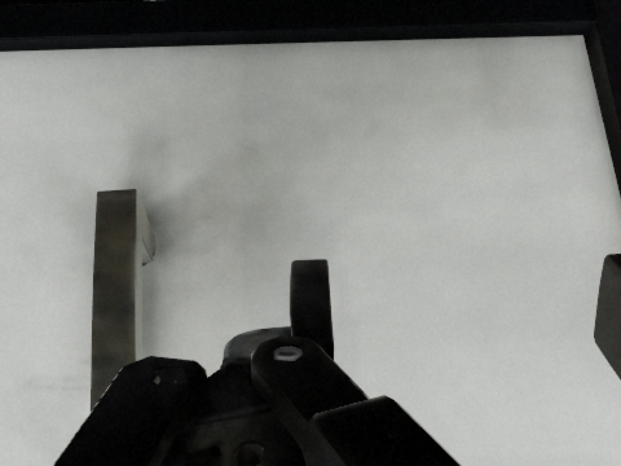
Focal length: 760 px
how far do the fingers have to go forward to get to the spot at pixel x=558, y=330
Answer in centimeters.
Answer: Close to 5.8 cm.
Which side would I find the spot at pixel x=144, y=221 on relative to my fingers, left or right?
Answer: The spot at pixel x=144, y=221? left.
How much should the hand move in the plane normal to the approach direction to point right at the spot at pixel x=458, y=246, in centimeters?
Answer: Go 1.8 cm right and 2.2 cm down.
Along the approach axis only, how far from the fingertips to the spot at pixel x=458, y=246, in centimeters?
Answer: Estimated 7.8 cm.
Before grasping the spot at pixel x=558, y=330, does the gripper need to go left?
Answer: No.
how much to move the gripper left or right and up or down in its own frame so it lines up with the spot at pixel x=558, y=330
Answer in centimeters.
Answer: It's 4.6 cm right and 4.2 cm down.
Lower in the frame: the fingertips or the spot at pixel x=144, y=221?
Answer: The fingertips are lower in the frame.
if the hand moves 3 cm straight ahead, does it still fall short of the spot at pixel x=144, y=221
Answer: Yes.
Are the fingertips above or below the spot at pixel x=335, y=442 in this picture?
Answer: The fingertips appear above the spot at pixel x=335, y=442 in the picture.
